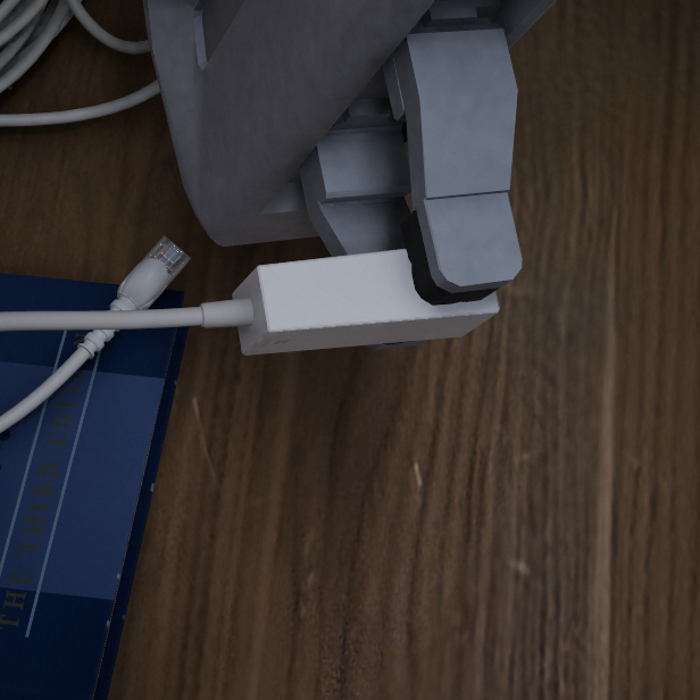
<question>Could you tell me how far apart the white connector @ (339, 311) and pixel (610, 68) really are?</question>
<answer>~35.1 cm</answer>
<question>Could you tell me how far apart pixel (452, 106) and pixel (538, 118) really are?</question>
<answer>~32.2 cm</answer>
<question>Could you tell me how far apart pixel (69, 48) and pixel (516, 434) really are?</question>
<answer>~23.9 cm</answer>
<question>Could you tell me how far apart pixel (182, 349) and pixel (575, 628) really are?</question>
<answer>~16.3 cm</answer>
